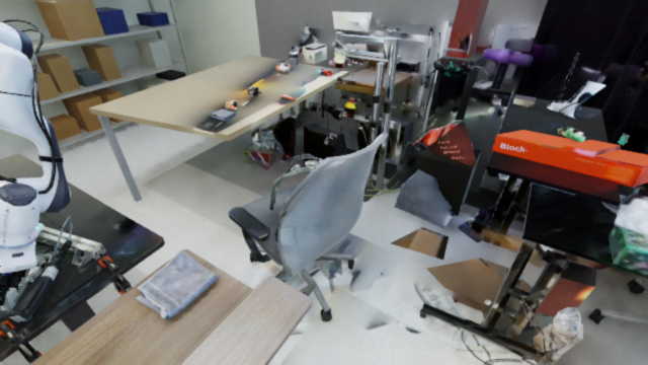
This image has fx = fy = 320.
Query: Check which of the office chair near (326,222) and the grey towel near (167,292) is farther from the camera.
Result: the office chair
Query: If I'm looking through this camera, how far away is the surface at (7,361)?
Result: about 58.2 in
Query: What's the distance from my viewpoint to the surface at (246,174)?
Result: about 108.8 in
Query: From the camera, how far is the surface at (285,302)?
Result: about 30.9 in
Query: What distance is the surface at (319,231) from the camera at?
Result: about 52.2 in
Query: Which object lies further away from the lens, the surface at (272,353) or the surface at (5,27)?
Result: the surface at (5,27)
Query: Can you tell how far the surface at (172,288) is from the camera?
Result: about 37.2 in
